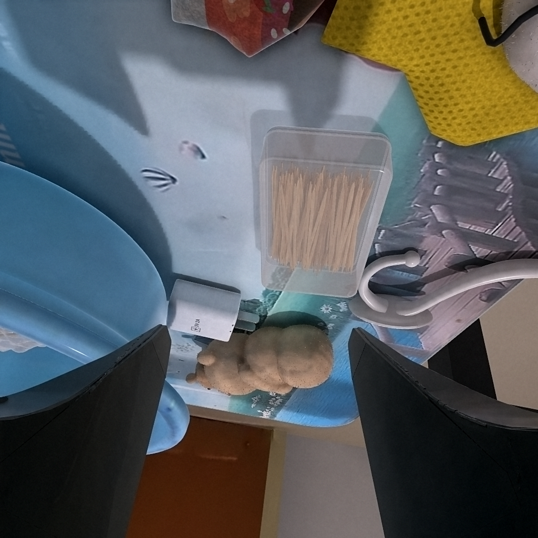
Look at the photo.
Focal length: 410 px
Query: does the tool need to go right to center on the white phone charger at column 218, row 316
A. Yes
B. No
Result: B
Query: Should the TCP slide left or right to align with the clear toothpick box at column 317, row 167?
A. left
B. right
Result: B
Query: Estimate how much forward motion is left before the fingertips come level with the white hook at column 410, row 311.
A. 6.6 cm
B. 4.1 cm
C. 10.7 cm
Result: A
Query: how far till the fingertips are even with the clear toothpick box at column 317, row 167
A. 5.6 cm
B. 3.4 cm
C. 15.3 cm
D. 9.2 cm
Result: A
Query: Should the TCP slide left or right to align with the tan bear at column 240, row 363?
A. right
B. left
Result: B
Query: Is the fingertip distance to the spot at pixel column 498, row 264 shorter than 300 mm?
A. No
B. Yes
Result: B
